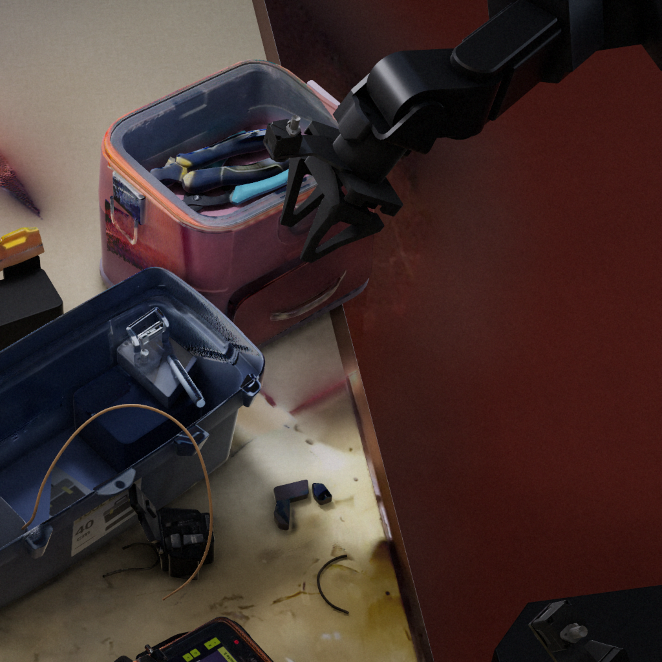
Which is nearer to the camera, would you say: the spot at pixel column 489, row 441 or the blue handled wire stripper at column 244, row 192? the blue handled wire stripper at column 244, row 192
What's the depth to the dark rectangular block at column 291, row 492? 1.59 m
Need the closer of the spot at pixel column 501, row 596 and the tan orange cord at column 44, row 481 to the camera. the tan orange cord at column 44, row 481
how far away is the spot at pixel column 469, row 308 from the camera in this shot 2.81 m
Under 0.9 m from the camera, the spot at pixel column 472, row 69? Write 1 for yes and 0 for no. 0
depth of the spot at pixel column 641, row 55 3.32 m
